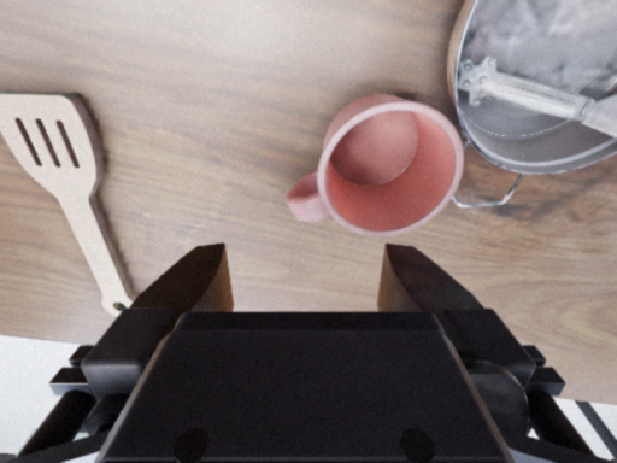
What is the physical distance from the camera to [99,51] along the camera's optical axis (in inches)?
5.52

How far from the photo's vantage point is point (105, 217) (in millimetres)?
189

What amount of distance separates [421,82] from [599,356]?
295mm

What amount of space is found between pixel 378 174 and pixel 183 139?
4.13 inches

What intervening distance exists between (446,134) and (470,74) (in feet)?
0.133

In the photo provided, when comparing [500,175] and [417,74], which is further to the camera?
[500,175]

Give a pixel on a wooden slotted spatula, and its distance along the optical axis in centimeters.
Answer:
(71,142), 15.4 centimeters

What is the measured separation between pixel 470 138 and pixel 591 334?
238mm

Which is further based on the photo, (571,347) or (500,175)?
(571,347)

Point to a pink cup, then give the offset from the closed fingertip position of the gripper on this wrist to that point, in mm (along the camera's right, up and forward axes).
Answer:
(419, 166), offset (56, 45, 51)

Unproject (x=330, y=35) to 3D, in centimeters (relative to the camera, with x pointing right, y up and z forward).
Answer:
(1.0, 8.6, 13.7)

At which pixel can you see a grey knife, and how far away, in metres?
(482, 87), 0.139 metres

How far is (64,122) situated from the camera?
148 millimetres

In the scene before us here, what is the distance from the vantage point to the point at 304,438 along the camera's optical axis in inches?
0.83

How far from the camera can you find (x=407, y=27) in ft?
0.446

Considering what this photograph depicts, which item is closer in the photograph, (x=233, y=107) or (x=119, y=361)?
(x=119, y=361)

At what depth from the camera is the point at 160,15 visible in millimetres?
133

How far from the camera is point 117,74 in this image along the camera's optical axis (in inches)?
5.73

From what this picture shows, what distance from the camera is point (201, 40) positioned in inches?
5.44

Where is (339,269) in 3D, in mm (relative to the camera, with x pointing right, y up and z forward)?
(21, -26, 214)
